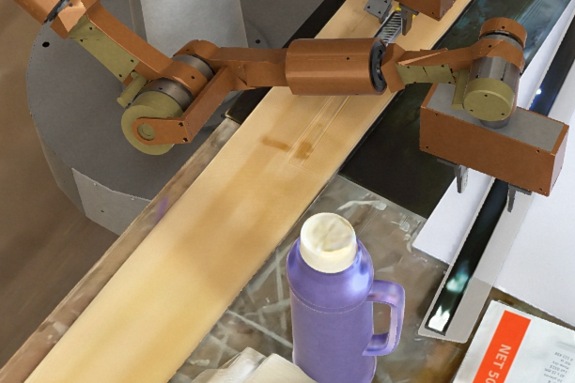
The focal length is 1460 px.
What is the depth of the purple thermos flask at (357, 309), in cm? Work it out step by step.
Actual size ≈ 11.9 cm
Edge pixels: (291, 309), (404, 309)
Size in pixels = 404 − 291 = 113 px
Depth = focal length × actual size / size in pixels = 1460 × 11.9 / 113 = 153.8 cm
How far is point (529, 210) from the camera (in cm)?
180.2
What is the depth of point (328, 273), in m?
1.44
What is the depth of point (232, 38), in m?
2.28
